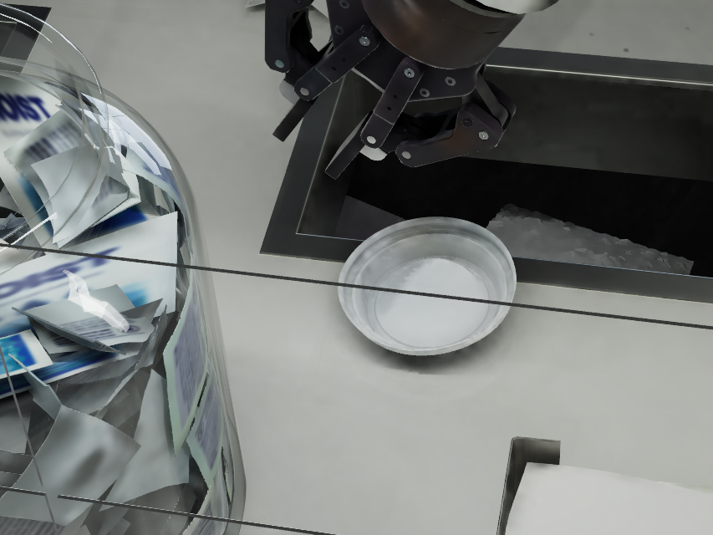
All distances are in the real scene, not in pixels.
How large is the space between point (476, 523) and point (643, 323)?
152mm

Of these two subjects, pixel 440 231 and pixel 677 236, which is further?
pixel 677 236

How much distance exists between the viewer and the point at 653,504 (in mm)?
726

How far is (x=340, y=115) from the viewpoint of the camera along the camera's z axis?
3.487 feet

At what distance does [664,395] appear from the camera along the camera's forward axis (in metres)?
0.892

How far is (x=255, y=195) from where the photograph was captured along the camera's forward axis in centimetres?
100.5

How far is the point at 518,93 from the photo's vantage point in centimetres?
107.6

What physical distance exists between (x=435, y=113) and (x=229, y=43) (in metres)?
0.253

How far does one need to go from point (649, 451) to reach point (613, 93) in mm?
273

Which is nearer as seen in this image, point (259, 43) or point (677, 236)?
point (259, 43)

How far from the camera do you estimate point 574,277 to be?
3.107 ft

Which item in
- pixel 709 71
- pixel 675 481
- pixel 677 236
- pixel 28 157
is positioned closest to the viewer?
pixel 28 157

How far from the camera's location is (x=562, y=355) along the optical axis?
91.3cm

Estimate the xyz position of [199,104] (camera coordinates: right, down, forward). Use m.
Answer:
(-0.094, -0.098, 1.059)

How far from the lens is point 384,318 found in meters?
0.932

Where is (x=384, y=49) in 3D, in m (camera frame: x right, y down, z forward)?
(0.013, -0.102, 0.832)

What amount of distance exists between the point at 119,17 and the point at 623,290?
38.2 cm

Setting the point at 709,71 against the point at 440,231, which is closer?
the point at 440,231

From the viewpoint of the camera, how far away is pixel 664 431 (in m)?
0.877

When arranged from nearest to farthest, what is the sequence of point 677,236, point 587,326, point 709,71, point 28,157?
point 28,157, point 587,326, point 709,71, point 677,236

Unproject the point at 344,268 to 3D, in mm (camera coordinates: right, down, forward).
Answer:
(-6, 1, 938)

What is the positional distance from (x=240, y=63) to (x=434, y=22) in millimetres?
326

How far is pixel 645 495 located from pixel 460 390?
18.7 centimetres
